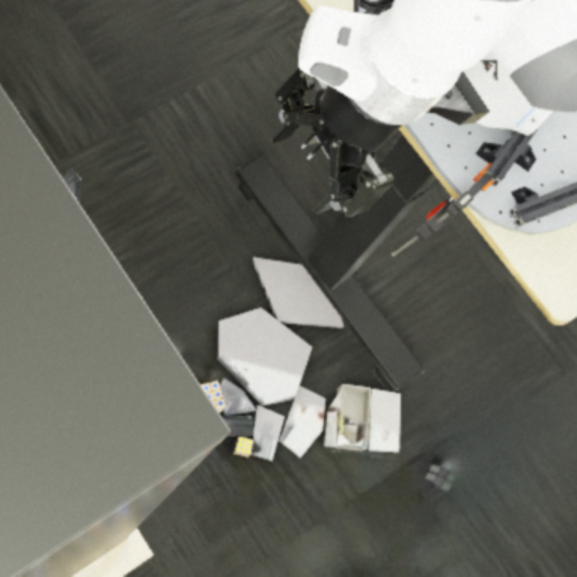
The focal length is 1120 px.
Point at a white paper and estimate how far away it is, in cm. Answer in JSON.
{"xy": [306, 410], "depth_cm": 237.6}
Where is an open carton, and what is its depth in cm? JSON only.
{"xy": [356, 431], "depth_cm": 237.4}
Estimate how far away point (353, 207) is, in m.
1.069
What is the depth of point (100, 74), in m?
2.611
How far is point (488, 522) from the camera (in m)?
2.341
